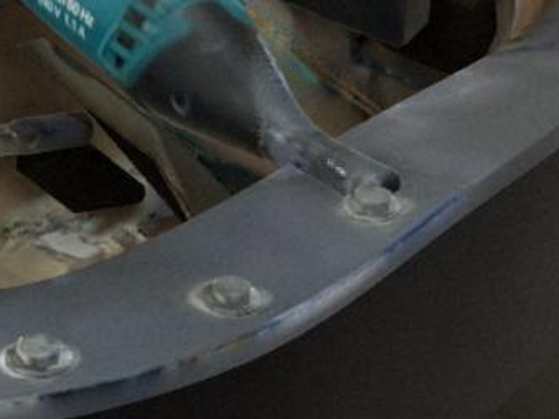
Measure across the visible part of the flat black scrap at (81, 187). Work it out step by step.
True span ≈ 2.4 cm
Edge pixels: (75, 147), (86, 210)
Span in pixels = √((86 − 75)² + (210 − 147)²) = 64 px
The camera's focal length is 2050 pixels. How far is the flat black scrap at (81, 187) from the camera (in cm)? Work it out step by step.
Distance = focal length × true span / span in pixels = 2050 × 2.4 / 64 = 76.9 cm
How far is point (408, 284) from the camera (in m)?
0.616
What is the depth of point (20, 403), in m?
0.511
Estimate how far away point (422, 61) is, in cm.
80.6
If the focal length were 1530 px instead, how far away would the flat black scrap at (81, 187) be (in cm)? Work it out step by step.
Distance = focal length × true span / span in pixels = 1530 × 2.4 / 64 = 57.4 cm
